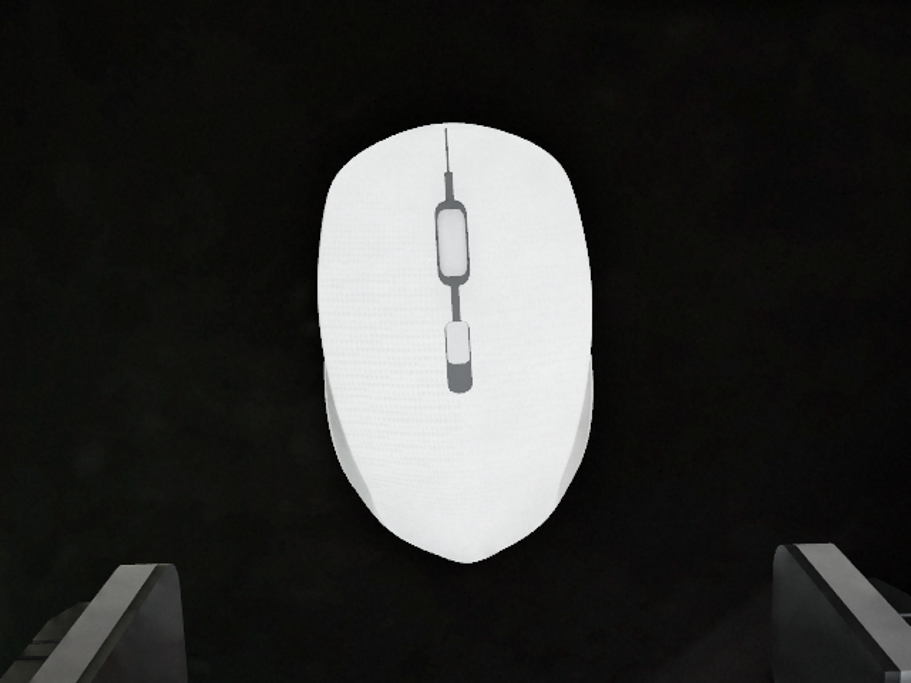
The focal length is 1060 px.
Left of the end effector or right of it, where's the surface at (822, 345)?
Pretty sure it's right.

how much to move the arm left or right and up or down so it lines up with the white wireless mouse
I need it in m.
Needs 0.006 m to the left and 0.012 m up to point at the white wireless mouse.

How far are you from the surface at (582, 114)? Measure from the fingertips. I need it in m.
It's 0.130 m.

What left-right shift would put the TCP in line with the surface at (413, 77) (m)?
Probably 0.012 m to the left.

